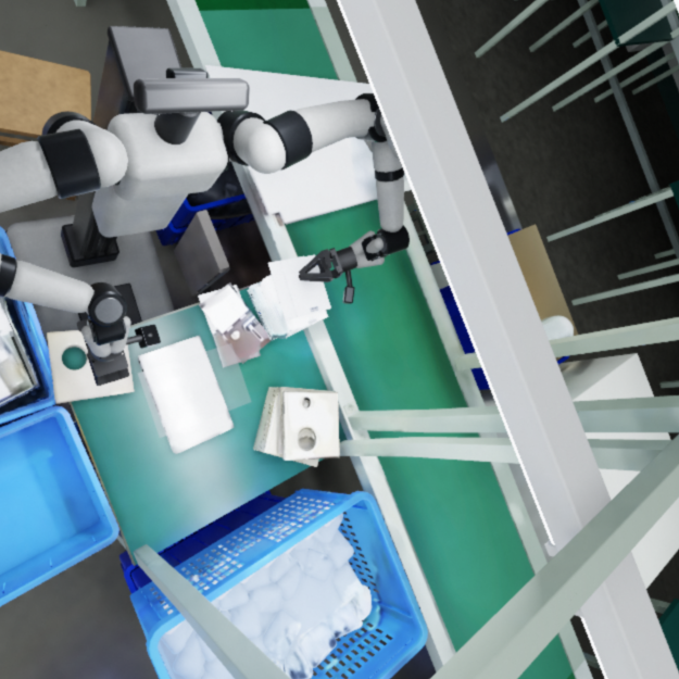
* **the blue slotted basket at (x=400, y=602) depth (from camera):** 1.43 m.
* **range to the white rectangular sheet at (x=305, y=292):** 1.32 m.
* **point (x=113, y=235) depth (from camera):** 1.12 m.
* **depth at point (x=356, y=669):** 1.33 m.
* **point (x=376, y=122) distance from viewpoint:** 0.98 m.
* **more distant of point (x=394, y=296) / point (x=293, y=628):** Point (x=394, y=296).
